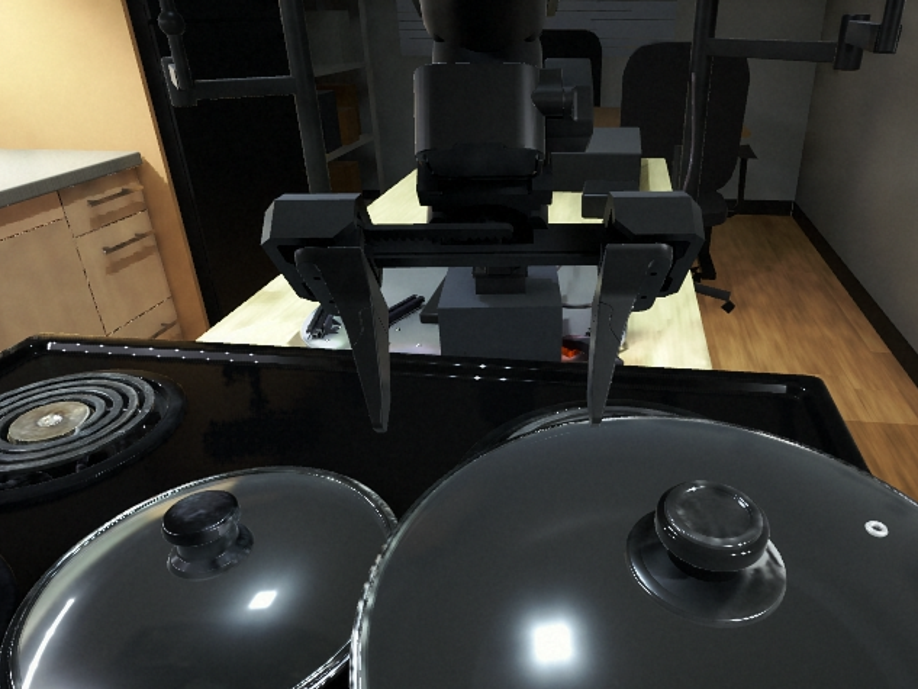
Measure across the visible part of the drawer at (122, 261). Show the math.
True span ~ 27.3 cm
Edge pixels: (110, 223), (140, 314)
Span in pixels = sqrt((140 - 110)**2 + (314 - 223)**2) = 96 px
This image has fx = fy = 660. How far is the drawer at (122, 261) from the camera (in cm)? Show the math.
Depth = focal length * true span / span in pixels = 660 * 27.3 / 96 = 187.7 cm
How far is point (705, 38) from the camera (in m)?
1.009
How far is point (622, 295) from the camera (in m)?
0.280
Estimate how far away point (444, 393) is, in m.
0.566
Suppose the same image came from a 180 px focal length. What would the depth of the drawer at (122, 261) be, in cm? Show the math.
Depth = focal length * true span / span in pixels = 180 * 27.3 / 96 = 51.2 cm
